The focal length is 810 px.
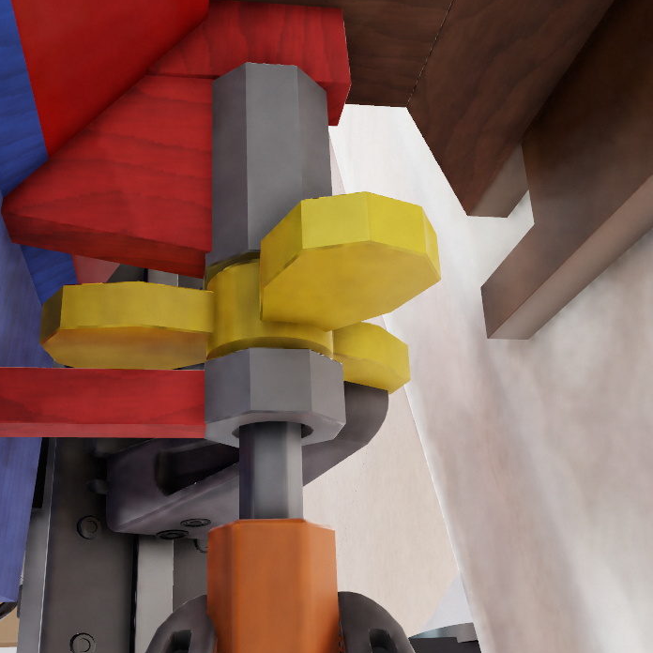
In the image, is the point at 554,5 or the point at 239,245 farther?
the point at 554,5

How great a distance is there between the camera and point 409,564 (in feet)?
5.43

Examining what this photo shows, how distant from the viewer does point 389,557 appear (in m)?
1.80

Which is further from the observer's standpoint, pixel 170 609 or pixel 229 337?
pixel 170 609

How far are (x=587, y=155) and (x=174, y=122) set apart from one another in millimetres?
77

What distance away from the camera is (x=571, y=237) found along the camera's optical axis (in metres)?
0.16

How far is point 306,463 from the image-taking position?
0.15 metres

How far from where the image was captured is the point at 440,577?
1.47 metres

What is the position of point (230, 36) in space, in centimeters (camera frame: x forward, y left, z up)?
(13.5, 1.6, 4.9)

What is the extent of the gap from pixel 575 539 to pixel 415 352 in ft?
0.41

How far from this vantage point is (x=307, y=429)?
0.12 metres

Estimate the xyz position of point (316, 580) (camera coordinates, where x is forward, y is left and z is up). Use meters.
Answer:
(0.104, 0.001, -0.033)

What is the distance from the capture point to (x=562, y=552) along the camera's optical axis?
18.2 cm

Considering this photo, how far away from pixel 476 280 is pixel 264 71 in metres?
0.12

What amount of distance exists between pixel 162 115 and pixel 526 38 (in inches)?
2.75

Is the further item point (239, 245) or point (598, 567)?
point (598, 567)

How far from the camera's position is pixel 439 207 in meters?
0.27
